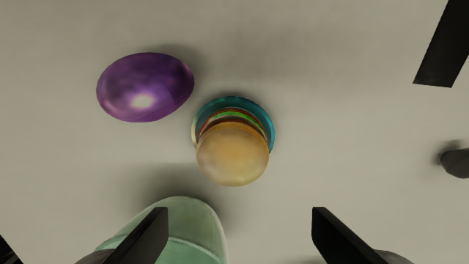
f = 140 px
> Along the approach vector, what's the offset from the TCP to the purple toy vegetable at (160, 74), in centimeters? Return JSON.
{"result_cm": 1.8}
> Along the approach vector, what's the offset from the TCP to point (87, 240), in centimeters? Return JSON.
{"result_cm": 15.6}
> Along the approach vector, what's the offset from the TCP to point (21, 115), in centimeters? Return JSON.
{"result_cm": 8.4}
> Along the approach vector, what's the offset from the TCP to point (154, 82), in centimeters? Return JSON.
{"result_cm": 1.5}
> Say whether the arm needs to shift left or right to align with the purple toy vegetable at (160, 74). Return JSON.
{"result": "left"}
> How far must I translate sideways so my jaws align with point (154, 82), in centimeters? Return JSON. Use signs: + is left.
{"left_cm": 6.4}
